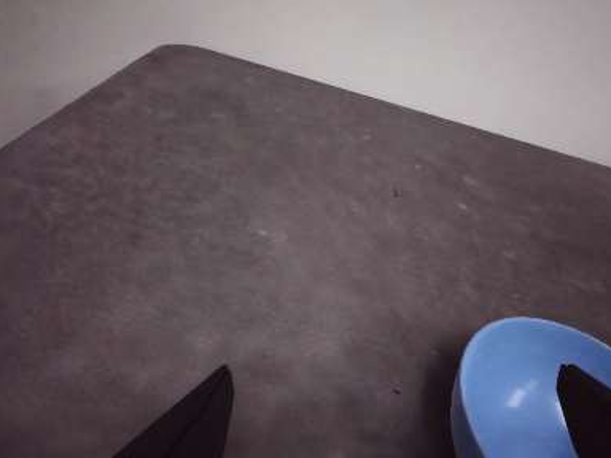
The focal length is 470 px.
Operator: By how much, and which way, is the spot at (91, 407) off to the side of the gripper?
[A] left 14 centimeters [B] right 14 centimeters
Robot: A
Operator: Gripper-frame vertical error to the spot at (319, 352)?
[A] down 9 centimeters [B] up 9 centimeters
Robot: A
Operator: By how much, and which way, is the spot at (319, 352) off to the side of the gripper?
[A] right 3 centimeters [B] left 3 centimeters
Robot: B
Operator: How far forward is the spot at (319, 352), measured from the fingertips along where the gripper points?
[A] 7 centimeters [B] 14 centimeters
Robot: B
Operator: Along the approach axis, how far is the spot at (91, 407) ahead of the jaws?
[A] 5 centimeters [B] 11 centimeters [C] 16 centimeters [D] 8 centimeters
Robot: D
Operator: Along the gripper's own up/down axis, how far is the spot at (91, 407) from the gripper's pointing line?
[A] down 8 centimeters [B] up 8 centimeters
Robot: A
